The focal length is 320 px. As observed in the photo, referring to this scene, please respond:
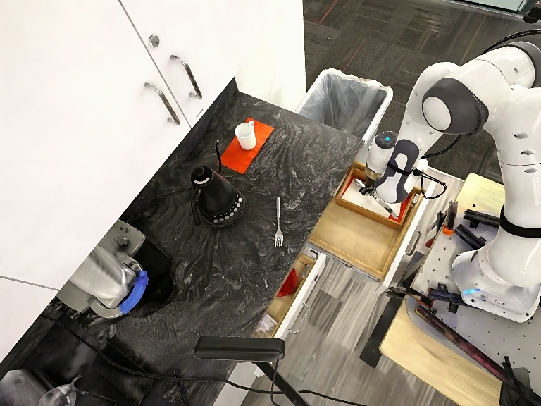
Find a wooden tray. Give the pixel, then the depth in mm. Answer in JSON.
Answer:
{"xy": [368, 213], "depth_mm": 1211}

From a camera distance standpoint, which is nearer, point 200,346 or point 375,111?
point 200,346

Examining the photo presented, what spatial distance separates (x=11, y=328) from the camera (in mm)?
586

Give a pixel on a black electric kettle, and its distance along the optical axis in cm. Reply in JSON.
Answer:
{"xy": [209, 195], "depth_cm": 104.9}

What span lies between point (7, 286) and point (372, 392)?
5.428ft

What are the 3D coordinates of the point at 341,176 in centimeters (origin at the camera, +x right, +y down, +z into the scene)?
(26.3, -9.8, 117.8)

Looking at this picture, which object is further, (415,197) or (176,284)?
(415,197)

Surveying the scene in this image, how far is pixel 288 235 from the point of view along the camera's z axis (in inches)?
43.66

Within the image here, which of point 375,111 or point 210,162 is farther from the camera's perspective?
point 375,111

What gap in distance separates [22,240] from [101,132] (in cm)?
22.2

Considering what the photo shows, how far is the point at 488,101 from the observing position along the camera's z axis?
542 mm

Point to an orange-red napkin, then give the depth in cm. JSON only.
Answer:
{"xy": [232, 161], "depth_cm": 126.7}

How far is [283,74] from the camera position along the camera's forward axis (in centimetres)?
175.1

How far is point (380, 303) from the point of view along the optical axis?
177.7cm

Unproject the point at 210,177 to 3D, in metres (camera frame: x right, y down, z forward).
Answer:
(-0.193, -0.080, 1.015)

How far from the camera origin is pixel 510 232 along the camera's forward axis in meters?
0.59

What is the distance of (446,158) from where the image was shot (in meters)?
2.10

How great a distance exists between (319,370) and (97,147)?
1.59 metres

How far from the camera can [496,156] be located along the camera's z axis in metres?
2.06

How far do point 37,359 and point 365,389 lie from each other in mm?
1440
